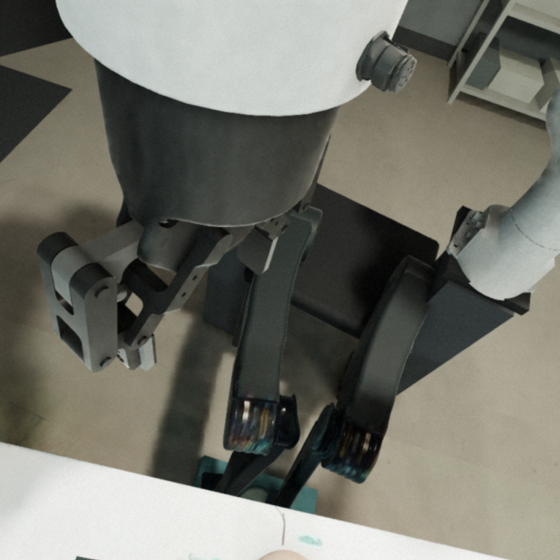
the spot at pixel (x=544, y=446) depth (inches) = 54.4
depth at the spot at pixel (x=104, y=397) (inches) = 46.2
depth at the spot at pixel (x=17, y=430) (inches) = 42.7
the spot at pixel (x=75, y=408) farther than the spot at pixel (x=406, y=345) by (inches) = 13.1
